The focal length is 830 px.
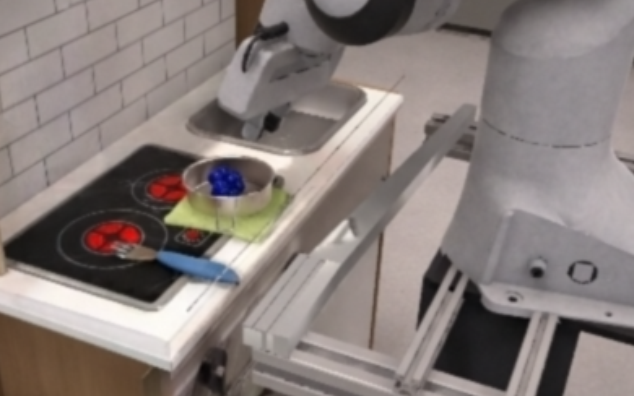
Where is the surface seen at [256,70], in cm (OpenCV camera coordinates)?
(-5.8, -12.1, 78.8)

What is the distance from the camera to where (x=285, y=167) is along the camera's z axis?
1002 millimetres

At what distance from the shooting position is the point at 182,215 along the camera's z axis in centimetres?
88.4

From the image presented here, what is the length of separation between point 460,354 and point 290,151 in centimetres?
37.6

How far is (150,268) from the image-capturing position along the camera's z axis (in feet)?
2.65

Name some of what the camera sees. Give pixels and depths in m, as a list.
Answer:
- fork (217,268): 0.788 m
- silver pot (260,177): 0.939 m

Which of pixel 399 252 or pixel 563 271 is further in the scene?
pixel 399 252

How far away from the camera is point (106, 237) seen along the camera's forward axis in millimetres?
850

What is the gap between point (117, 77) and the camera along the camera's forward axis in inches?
39.99

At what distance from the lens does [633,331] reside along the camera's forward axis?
26.21 inches

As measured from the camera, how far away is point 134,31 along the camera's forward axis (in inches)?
40.37

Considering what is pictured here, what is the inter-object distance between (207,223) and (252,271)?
86 mm

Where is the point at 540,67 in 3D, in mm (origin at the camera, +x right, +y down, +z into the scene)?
(167, -98, 621)

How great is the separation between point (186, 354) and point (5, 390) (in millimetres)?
343

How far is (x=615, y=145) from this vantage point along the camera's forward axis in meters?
2.31

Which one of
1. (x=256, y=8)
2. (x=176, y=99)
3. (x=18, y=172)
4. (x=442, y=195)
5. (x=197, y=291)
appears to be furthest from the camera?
(x=442, y=195)

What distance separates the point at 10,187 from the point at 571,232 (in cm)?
57.3

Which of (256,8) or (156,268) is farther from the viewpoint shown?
(256,8)
